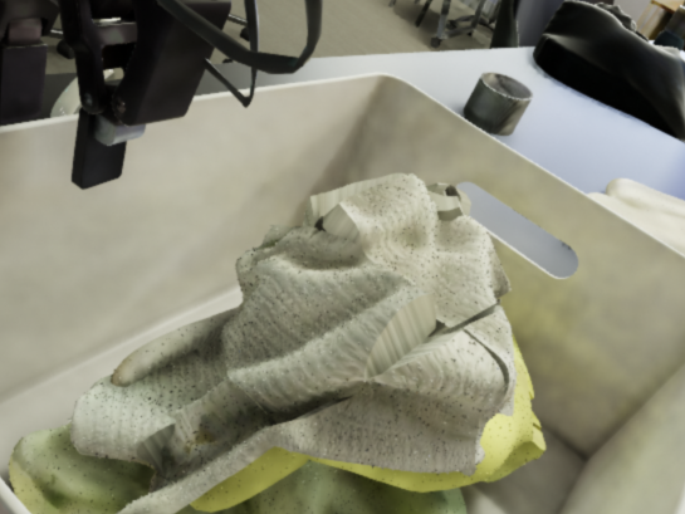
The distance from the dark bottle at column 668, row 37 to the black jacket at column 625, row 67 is 0.485 m.
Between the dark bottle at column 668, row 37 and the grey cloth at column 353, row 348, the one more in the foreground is the grey cloth.
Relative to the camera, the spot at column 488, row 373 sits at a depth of 0.270 m.
